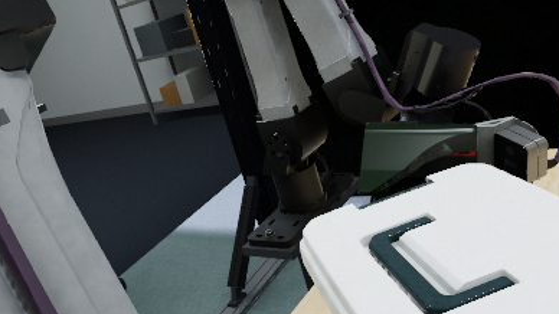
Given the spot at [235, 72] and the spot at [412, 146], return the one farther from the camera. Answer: The spot at [235, 72]
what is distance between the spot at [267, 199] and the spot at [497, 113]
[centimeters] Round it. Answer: 79 cm
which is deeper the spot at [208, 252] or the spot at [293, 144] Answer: The spot at [208, 252]
